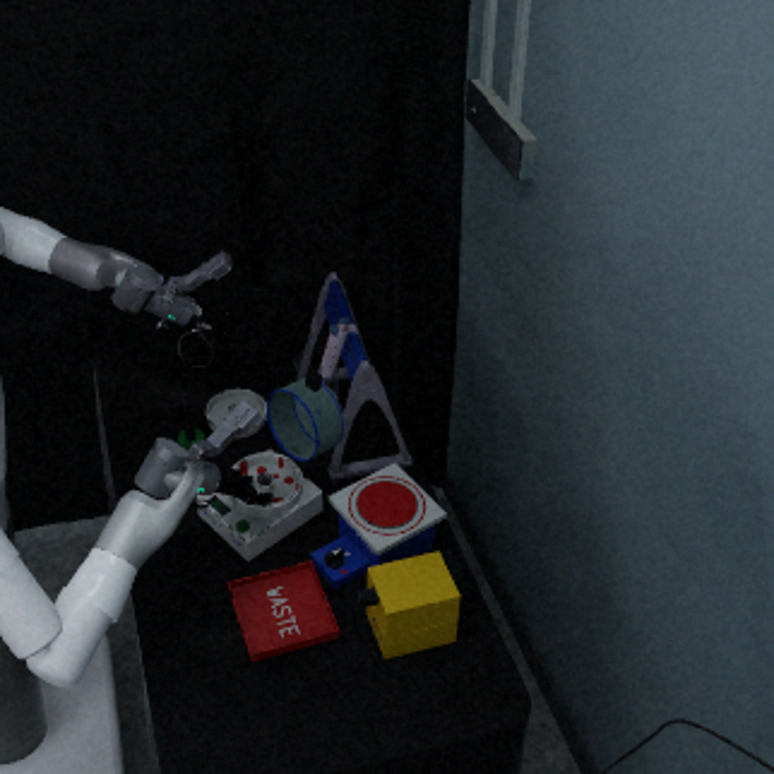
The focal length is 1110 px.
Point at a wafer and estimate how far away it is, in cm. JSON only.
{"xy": [388, 510], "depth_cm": 196.2}
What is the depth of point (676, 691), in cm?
192.3
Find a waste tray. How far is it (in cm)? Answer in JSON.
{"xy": [282, 626], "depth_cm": 190.0}
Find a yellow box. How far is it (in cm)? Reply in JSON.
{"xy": [402, 590], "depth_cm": 180.2}
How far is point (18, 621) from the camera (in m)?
1.563
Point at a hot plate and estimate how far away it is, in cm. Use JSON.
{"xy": [337, 554], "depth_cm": 196.5}
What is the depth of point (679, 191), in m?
1.593
